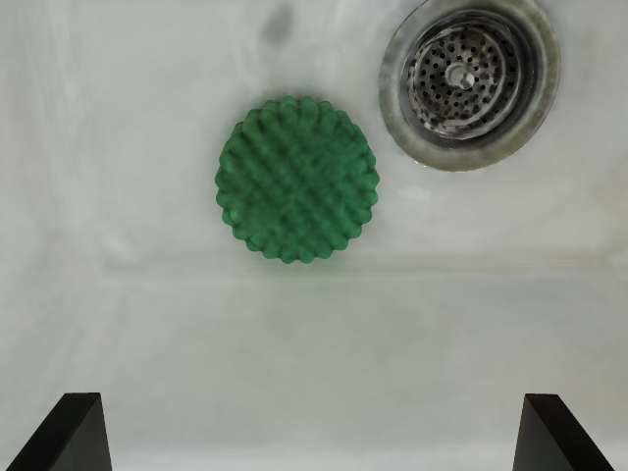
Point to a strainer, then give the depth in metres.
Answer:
(451, 67), 0.346 metres

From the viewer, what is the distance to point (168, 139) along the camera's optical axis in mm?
323

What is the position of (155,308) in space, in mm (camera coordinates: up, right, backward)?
(-46, -99, -322)

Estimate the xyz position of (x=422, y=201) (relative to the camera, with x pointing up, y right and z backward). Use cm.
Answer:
(2.3, 7.4, -35.3)

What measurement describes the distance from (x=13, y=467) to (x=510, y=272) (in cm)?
32.7

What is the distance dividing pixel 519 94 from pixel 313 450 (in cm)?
25.7

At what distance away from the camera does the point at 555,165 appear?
13.58 inches

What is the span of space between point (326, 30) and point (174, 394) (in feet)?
0.72

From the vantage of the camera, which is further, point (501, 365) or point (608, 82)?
point (608, 82)

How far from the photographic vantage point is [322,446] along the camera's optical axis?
0.764ft

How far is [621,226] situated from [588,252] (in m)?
0.03

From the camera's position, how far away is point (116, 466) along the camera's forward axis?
0.23 m

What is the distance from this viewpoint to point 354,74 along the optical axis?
1.044ft

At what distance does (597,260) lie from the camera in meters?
0.36

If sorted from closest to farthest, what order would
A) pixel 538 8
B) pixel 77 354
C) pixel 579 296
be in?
pixel 77 354, pixel 538 8, pixel 579 296

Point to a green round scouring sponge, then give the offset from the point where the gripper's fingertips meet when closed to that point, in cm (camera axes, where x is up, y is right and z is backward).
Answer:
[294,167], offset (7.5, -1.1, -17.3)

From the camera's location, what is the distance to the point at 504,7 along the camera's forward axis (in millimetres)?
303

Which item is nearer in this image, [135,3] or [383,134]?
[135,3]

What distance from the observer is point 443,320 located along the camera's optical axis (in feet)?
1.02
